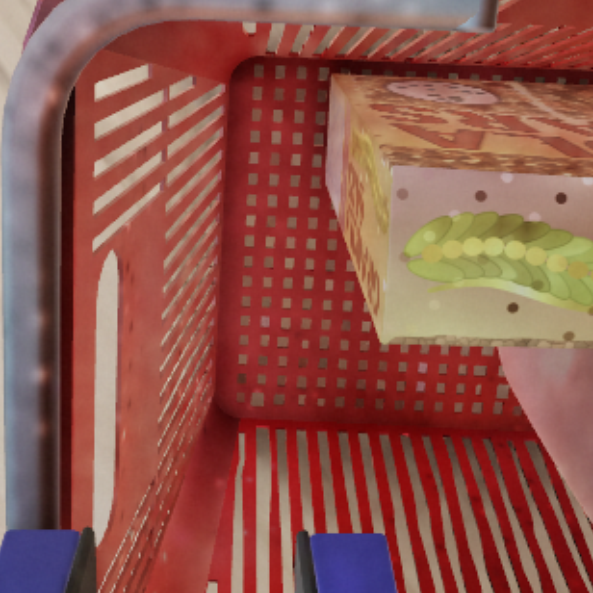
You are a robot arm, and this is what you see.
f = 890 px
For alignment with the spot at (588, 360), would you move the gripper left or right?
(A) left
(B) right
B
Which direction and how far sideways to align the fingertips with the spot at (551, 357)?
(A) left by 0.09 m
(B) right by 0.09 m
B
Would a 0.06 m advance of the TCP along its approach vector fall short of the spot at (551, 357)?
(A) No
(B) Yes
B
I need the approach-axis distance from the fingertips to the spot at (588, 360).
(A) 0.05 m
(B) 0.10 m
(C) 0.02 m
B
